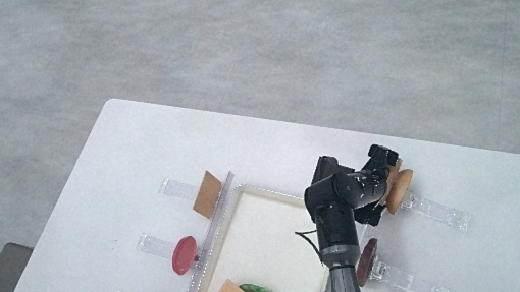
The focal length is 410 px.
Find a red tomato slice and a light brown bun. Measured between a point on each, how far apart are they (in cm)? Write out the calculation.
Red tomato slice: at (186, 250), depth ≈ 85.3 cm
Light brown bun: at (395, 201), depth ≈ 76.1 cm
Gap across the image ≈ 42.1 cm
Depth gap = 85.3 - 76.1 = 9.2 cm
Distance = √(gap across the image² + depth gap²) = √(42.1² + 9.2²) = 43.1 cm
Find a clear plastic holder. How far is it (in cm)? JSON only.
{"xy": [386, 276], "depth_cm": 78.2}
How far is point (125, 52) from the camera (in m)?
2.334
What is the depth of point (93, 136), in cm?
113.2
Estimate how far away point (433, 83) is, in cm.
175.6
